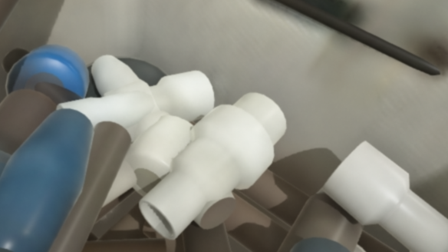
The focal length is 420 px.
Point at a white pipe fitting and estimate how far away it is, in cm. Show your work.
Position in the image: (175, 163)
Opposite edges: (78, 99), (252, 184)
Apparent size = sqrt((252 - 78)^2 + (184 - 99)^2) = 194 px
Physical size: about 8.6 cm
Distance from the camera = focal length * physical size / apparent size = 420 * 8.6 / 194 = 18.6 cm
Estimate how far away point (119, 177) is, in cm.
18.5
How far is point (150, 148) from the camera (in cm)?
18.1
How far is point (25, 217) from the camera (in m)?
0.099
